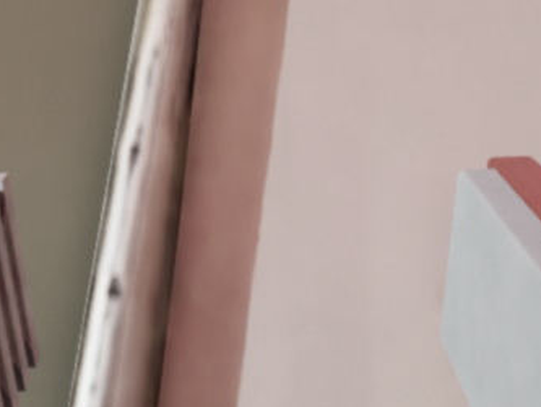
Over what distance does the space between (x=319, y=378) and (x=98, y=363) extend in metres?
0.056

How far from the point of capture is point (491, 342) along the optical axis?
61mm

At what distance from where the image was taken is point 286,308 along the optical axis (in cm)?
17.0

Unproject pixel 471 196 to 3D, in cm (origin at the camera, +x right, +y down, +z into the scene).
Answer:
(1.7, 0.0, 6.6)

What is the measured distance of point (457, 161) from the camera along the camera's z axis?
195 millimetres

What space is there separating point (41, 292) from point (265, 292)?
0.165 ft

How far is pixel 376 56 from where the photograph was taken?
0.663 feet

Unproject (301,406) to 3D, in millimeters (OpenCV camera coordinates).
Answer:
(7, 44, 162)

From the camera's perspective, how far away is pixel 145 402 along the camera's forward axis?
154 mm

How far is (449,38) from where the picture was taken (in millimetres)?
209

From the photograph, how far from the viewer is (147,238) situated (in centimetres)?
15.4

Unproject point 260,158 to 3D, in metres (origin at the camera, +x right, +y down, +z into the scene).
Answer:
(-0.003, -0.010, 0.184)

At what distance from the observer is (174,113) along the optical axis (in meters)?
0.175

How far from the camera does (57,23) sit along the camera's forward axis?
191 millimetres
